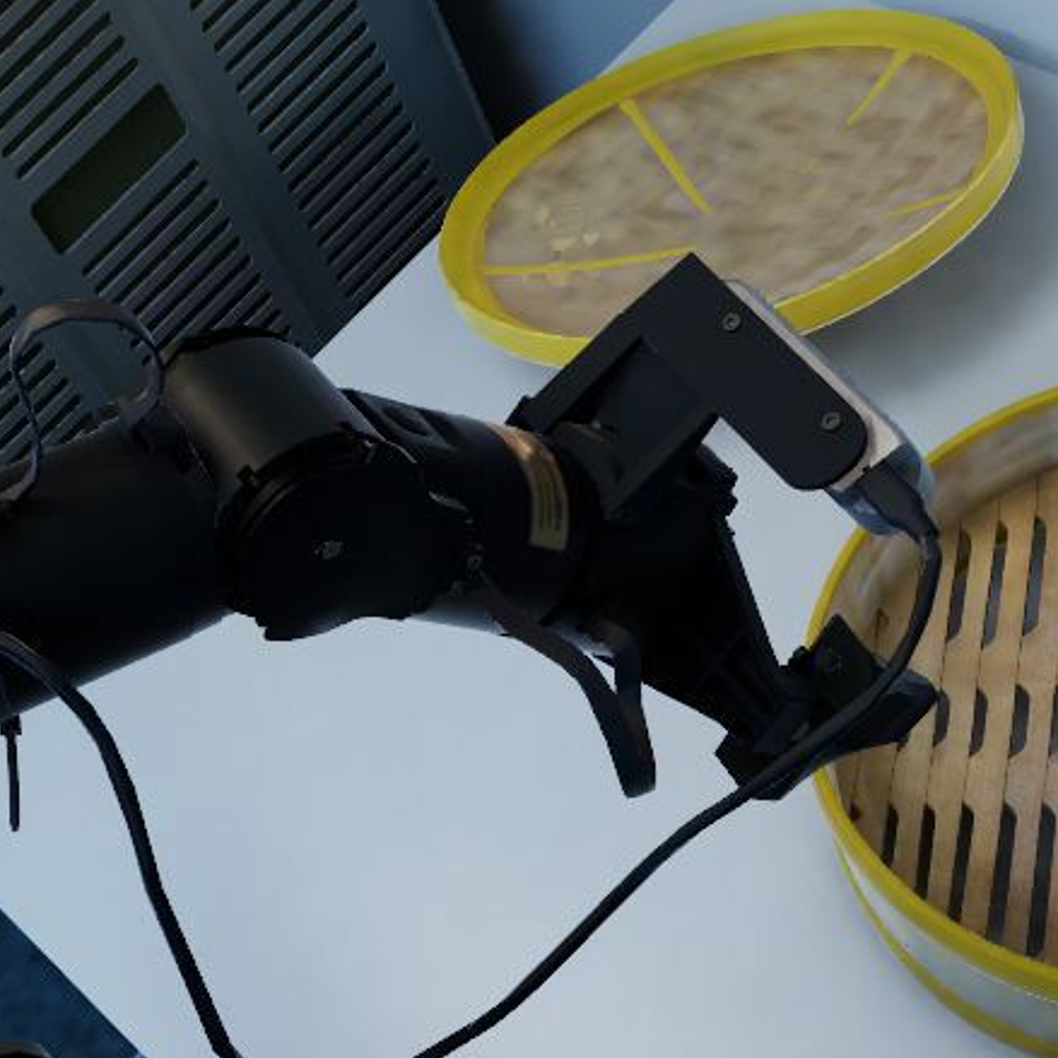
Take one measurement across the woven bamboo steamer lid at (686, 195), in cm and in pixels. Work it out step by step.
True size ~ 26.2 cm
Edge pixels: (438, 245), (1024, 128)
Size in pixels = sqrt((1024 - 438)**2 + (245 - 128)**2) = 598 px
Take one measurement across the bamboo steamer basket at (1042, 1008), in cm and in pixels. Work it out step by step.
True size ~ 23.8 cm
Edge pixels: (994, 412), (994, 1038)
Size in pixels = 1038 - 412 = 626 px
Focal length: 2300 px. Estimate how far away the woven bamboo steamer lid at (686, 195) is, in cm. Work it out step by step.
Distance = focal length * true size / size in pixels = 2300 * 26.2 / 598 = 100.8 cm
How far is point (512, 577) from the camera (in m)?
0.611
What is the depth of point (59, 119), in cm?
116.3
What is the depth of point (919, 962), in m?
0.831
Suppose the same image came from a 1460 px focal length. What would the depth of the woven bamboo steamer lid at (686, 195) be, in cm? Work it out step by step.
Distance = focal length * true size / size in pixels = 1460 * 26.2 / 598 = 64.0 cm
